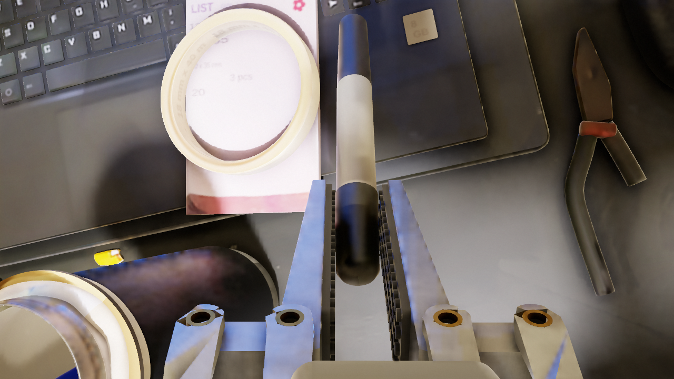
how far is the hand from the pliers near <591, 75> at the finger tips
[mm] 237 mm.
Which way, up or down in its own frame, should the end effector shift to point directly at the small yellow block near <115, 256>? Down.
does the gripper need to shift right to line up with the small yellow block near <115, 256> No.
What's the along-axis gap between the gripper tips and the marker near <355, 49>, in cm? 8.0 cm.
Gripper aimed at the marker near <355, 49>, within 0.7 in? No.
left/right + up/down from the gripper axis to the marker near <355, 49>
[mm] 1 mm right, 38 mm up.
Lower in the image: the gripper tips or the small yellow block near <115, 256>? The small yellow block near <115, 256>.
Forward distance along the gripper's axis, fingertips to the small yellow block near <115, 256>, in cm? 19.5 cm.
